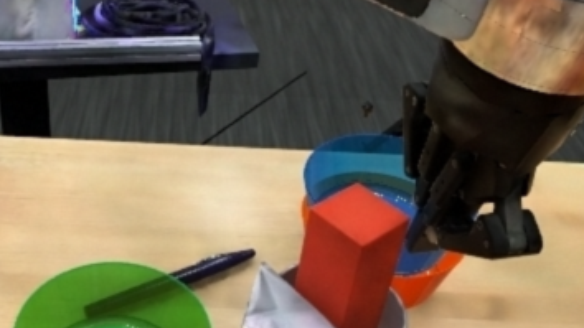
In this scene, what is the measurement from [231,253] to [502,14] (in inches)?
11.76

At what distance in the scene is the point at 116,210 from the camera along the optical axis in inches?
23.14

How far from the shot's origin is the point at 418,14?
1.122 ft

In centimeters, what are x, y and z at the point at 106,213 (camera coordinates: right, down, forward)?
(-15.2, 4.1, 58.2)

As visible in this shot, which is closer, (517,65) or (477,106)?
(517,65)

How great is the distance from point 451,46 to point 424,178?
0.341 ft

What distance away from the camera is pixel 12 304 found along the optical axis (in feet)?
1.597

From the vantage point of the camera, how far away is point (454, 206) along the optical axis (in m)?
0.436

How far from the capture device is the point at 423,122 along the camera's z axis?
47.3 centimetres

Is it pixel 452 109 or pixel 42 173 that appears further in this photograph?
pixel 42 173

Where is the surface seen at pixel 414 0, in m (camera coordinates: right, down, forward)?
(0.053, -0.073, 0.339)

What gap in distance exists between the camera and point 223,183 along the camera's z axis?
2.100 feet

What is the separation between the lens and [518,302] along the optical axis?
577 mm

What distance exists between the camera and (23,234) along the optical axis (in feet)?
1.789

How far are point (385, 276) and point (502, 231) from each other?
0.061m

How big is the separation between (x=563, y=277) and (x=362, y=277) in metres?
0.290

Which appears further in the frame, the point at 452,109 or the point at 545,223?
the point at 545,223
